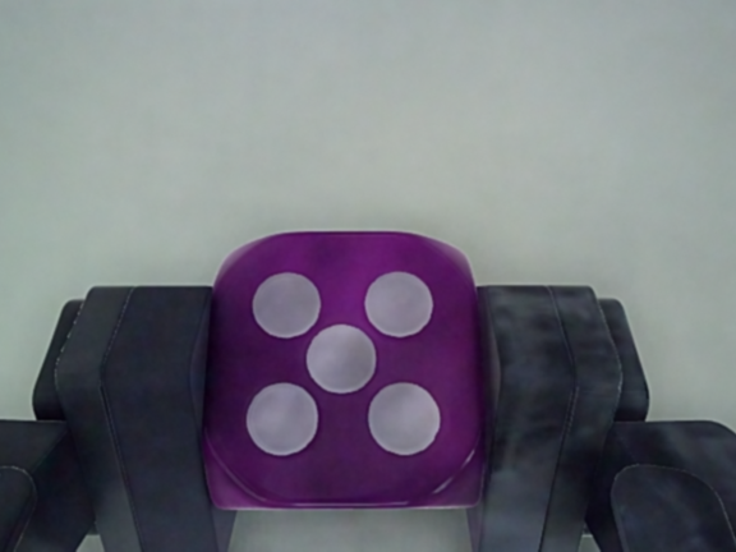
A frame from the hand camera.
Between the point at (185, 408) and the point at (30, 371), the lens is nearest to the point at (185, 408).
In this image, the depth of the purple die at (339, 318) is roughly 8.7 cm.
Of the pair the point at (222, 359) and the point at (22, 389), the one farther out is the point at (22, 389).
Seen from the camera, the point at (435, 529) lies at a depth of 12.1 cm.
